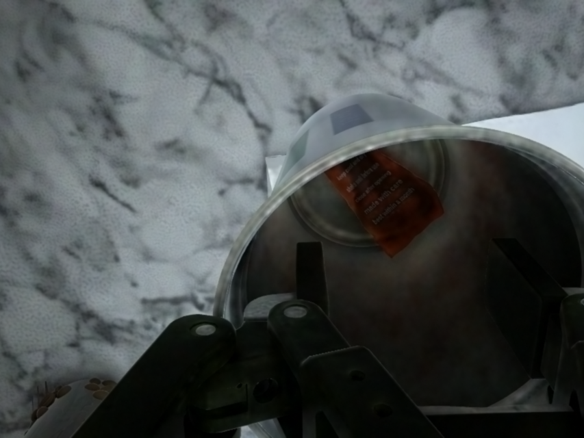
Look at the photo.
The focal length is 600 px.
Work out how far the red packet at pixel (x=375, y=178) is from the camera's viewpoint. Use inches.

The camera is 9.2 inches from the red packet at pixel (x=375, y=178).

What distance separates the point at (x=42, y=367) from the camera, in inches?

Its depth is about 15.6 inches.

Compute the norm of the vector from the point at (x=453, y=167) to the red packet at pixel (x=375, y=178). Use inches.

approx 1.2 inches

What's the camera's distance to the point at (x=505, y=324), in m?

The camera is 0.154 metres from the point at (x=505, y=324).

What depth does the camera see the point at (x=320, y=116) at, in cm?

Depth: 21.1 centimetres.

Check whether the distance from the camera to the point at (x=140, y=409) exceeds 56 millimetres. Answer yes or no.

yes

